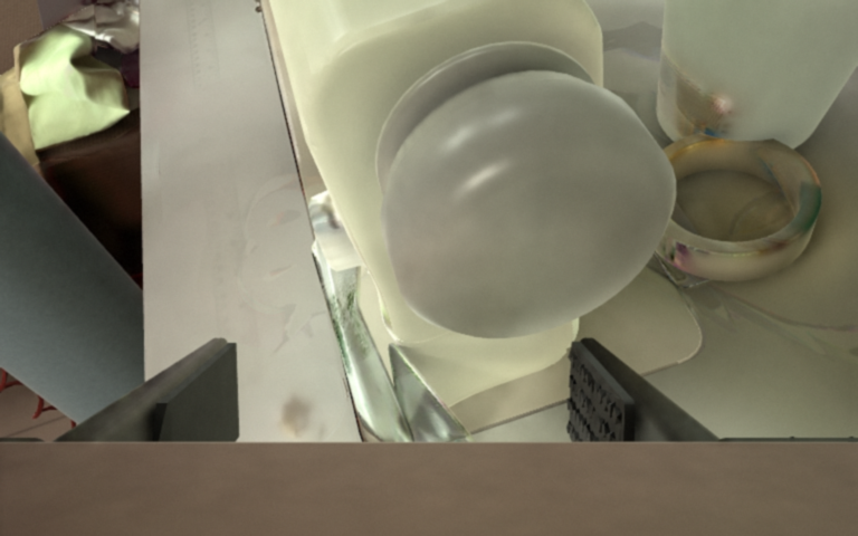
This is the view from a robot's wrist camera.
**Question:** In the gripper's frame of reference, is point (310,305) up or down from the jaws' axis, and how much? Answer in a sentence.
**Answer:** The up/down move of the end effector in its own frame that lines it up with point (310,305) is 23mm down.

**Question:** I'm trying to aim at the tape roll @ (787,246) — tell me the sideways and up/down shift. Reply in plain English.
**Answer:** Needs 187mm right and 18mm up to point at the tape roll @ (787,246).

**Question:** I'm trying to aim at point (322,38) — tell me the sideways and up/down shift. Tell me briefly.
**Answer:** Needs 24mm left and 92mm up to point at point (322,38).

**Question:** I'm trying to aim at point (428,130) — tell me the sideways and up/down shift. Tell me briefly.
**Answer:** Needs 6mm right and 65mm up to point at point (428,130).

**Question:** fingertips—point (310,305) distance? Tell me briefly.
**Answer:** approx 258mm

